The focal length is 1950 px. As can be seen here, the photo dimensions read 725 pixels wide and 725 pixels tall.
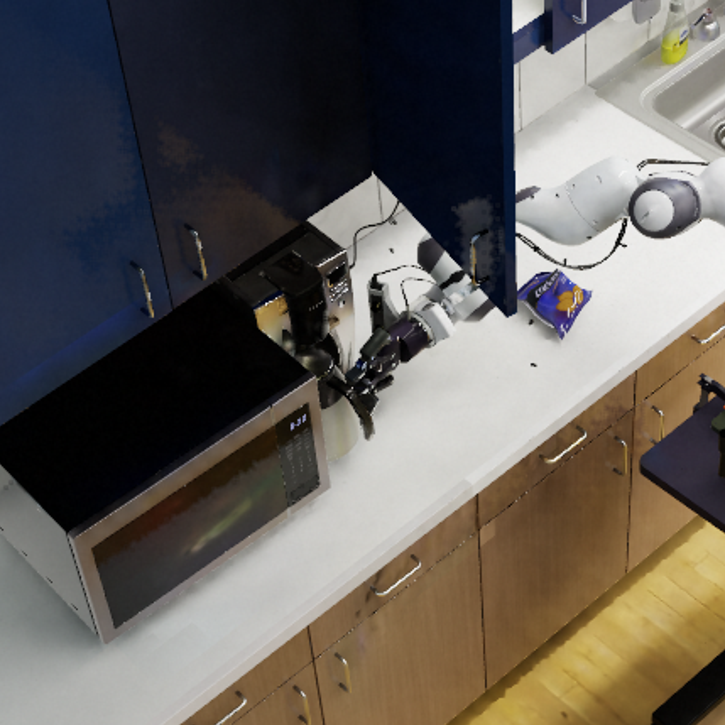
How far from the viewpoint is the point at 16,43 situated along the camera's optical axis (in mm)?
2600

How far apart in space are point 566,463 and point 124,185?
131.2cm

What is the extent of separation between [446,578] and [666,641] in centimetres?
78.4

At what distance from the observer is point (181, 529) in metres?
3.310

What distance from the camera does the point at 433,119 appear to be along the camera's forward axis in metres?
2.979

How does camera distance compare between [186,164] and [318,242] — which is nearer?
[186,164]

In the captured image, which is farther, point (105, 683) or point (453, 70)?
point (105, 683)

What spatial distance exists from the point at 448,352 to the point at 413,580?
45.3cm

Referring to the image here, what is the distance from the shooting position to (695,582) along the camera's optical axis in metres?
4.428

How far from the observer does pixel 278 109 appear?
9.987 ft

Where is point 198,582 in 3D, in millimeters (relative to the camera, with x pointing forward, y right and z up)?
(3463, -292, -392)

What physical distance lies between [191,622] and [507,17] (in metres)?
1.296

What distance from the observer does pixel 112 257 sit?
2.957m

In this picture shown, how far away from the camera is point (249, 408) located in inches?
129.55

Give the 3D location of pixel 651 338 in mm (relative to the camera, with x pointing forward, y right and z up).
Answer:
(3779, 557, 45)

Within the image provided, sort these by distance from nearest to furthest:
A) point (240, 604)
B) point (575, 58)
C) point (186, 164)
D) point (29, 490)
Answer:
point (186, 164) → point (29, 490) → point (240, 604) → point (575, 58)

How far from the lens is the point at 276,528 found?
11.590 ft
